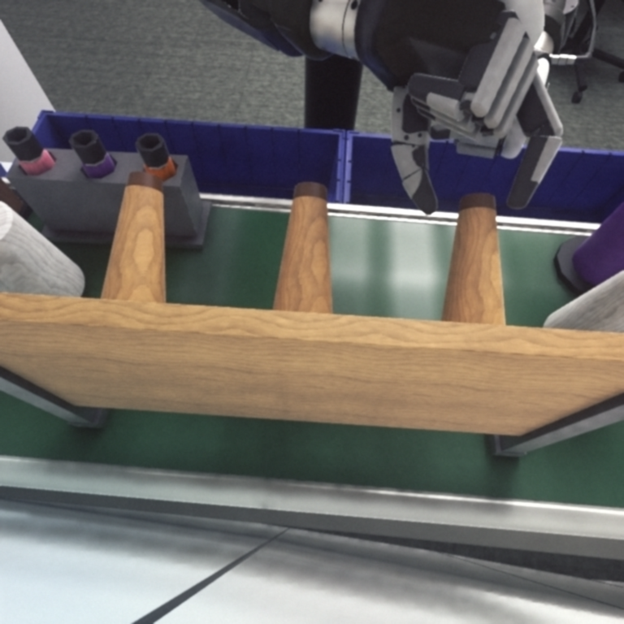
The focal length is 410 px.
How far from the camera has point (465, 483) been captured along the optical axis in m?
0.351

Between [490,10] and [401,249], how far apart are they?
26.1cm

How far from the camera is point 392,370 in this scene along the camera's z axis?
209 mm

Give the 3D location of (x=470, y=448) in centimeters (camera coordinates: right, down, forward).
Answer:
(14.2, 12.2, 36.5)

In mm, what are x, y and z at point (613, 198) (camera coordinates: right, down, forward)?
(520, -196, 706)

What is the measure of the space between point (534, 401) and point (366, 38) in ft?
0.841

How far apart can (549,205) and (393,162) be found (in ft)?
0.996

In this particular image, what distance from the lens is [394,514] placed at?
33.8 cm

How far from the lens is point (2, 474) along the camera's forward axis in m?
0.344

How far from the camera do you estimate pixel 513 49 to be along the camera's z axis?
0.225m

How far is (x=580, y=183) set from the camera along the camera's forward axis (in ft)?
2.257

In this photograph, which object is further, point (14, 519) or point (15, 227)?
point (15, 227)

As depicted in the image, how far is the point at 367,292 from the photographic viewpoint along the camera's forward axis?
43.7 centimetres

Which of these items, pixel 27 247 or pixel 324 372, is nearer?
pixel 324 372

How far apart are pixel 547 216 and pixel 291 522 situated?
664 mm

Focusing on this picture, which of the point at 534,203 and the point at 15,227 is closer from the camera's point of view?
the point at 15,227

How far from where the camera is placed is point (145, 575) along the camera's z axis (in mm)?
159
